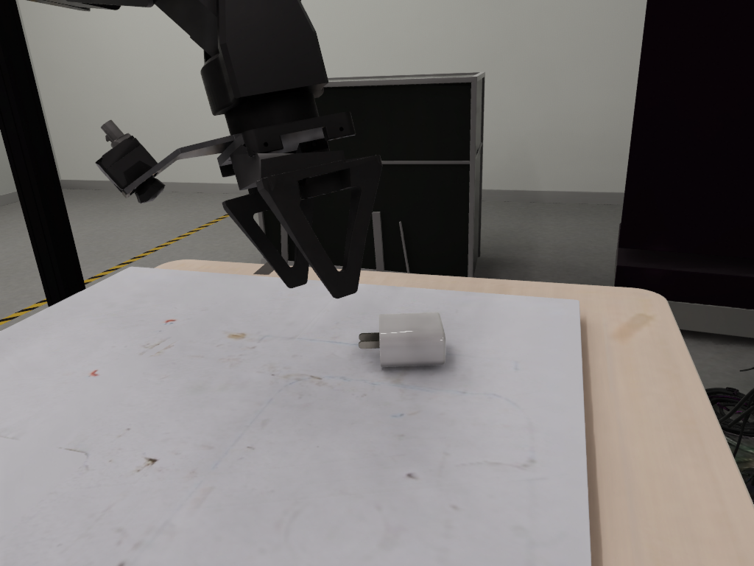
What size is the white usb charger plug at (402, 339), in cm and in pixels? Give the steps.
Real size ~ 6.5 cm
Edge pixels: (360, 341), (445, 338)
Size in pixels = sqrt((445 - 360)**2 + (341 - 338)**2) = 85 px
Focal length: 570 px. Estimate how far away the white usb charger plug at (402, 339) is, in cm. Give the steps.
Distance = focal length * real size / size in pixels = 570 * 6.5 / 85 = 43.6 cm
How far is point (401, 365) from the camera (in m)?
0.43
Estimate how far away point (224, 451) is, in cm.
34.6
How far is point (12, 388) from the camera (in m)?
0.43
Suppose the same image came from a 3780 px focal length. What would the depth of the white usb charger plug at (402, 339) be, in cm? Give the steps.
Distance = focal length * real size / size in pixels = 3780 * 6.5 / 85 = 289.1 cm
